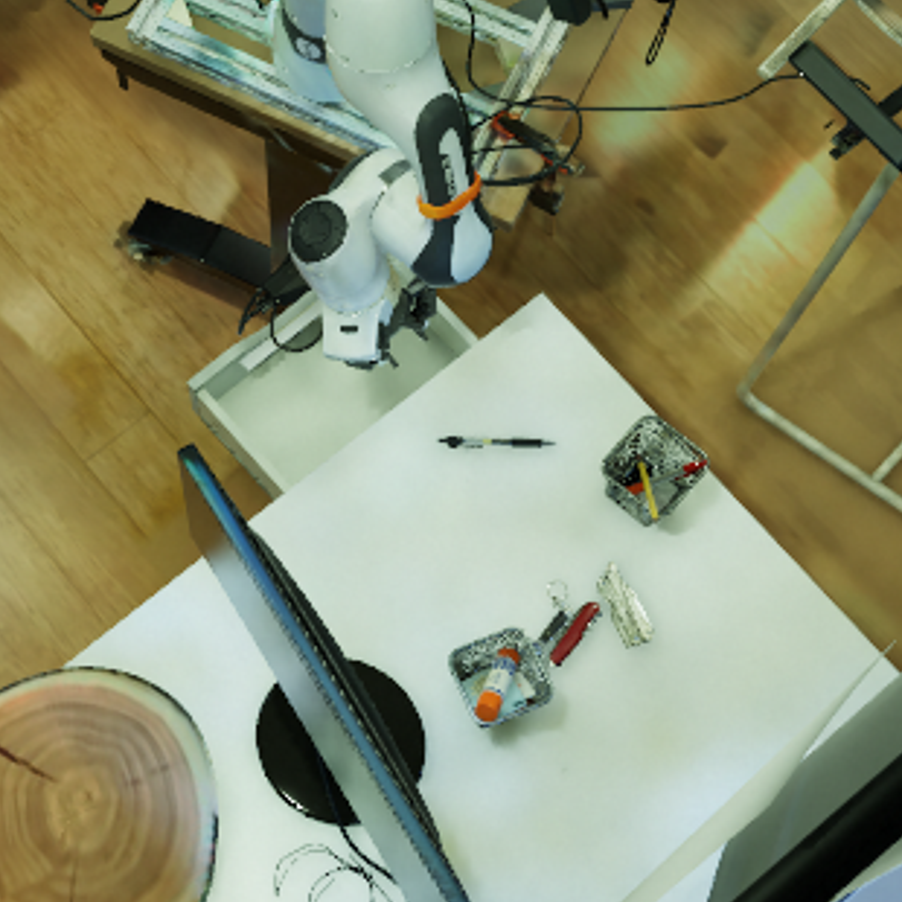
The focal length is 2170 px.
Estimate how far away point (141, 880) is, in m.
2.47
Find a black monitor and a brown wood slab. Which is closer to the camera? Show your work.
Black monitor: at (356, 763), depth ≈ 218.6 cm
Brown wood slab: at (24, 821), depth ≈ 249.2 cm
Comparison: 218.6 < 249.2
Closer: black monitor
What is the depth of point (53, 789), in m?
2.50
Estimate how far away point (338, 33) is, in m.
2.13
